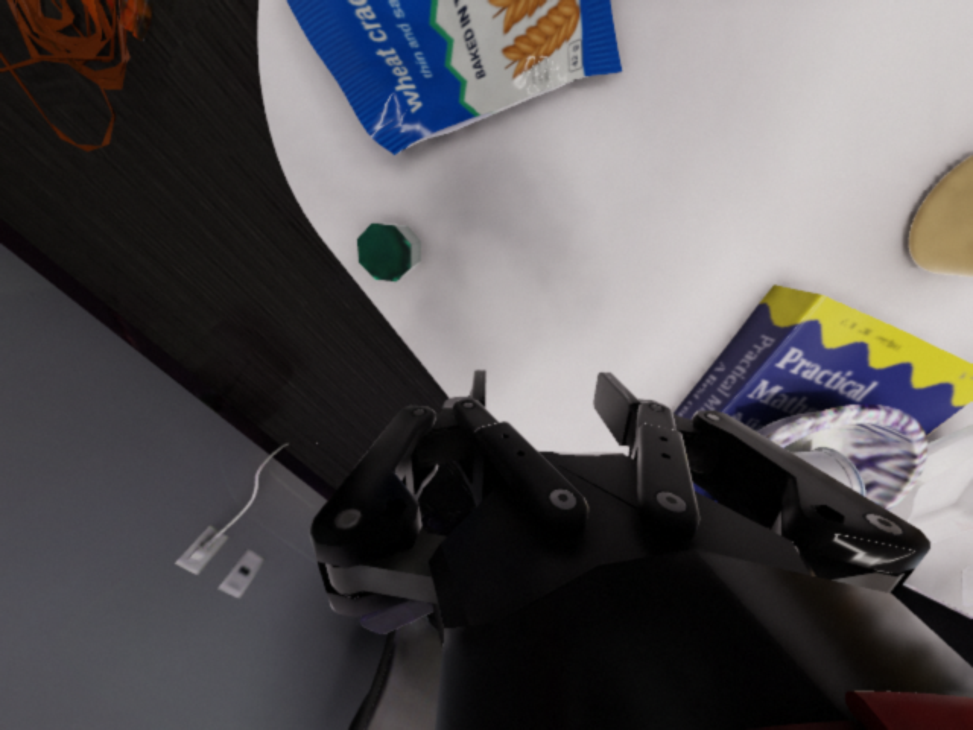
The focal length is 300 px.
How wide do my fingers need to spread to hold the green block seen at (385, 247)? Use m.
about 0.045 meters
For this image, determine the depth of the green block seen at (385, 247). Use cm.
about 20.7 centimeters
